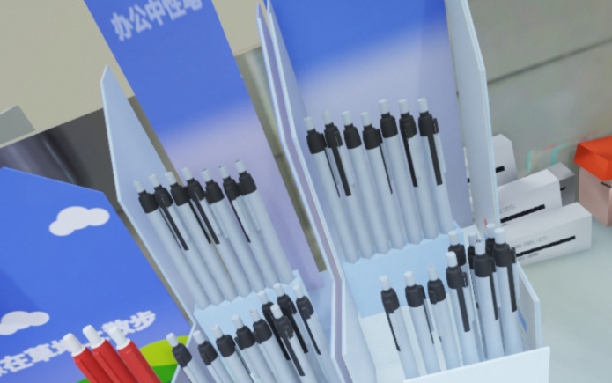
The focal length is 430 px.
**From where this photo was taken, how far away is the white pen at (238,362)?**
Around 29.0 centimeters.

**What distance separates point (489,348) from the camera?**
Around 29.7 centimeters.

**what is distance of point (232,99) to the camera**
Around 32.9 centimeters.

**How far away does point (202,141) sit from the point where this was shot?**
Around 34.1 centimeters.

